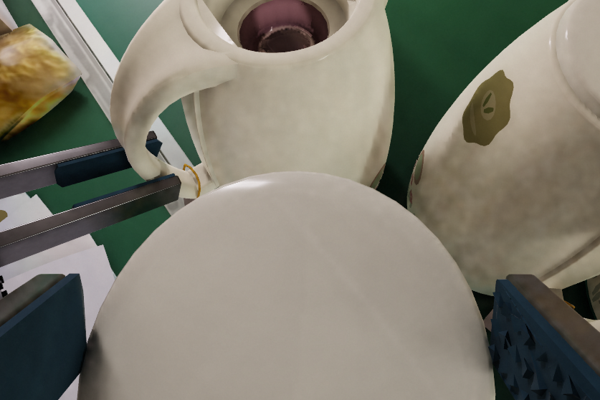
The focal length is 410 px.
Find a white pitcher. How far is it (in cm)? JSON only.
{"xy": [248, 53], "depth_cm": 17.2}
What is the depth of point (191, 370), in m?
0.081
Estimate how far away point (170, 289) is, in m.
0.090
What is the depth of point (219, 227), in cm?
9.8
